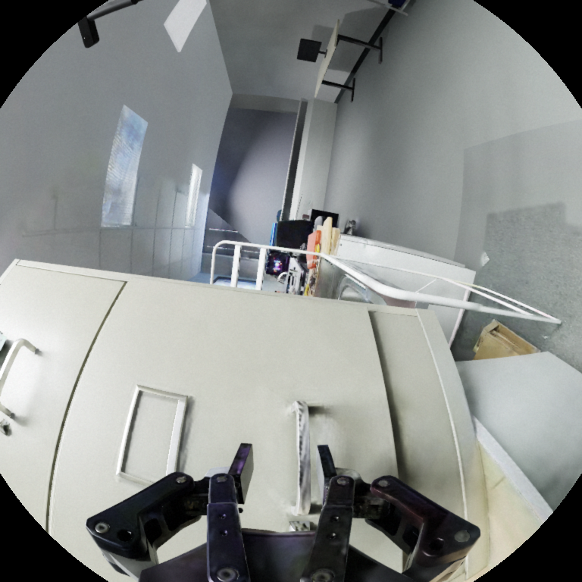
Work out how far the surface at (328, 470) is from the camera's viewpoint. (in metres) approximately 0.096 m
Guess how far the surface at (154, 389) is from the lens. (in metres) approximately 0.170 m
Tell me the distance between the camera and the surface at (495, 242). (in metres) approximately 0.901 m
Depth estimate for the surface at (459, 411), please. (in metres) approximately 0.203 m
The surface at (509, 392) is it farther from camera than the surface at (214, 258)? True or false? false
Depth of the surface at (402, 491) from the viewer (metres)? approximately 0.067 m
